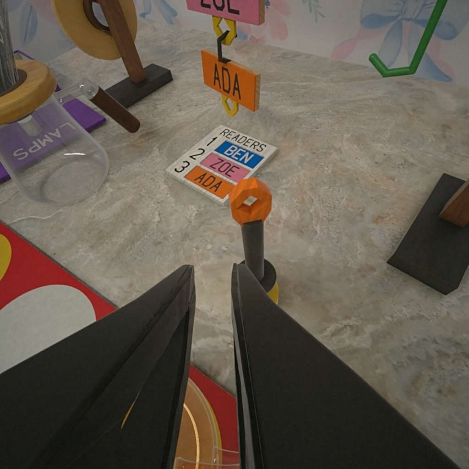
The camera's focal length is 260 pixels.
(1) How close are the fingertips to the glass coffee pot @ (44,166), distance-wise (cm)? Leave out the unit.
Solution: 27.4
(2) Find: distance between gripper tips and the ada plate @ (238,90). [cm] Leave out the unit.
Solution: 23.2
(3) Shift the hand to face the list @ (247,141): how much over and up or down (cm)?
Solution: right 2.4, then up 0.3
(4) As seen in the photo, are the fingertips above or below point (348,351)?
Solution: Above
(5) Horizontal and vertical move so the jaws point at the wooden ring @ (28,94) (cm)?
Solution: left 17.2, then up 5.8
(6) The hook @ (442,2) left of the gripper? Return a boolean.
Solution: False
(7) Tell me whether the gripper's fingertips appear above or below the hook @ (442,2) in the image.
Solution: Below
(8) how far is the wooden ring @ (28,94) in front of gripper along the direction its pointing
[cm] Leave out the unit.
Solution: 18.3
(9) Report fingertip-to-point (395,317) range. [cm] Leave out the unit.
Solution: 19.0
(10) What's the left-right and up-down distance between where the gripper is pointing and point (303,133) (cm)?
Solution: right 10.1, then up 1.1
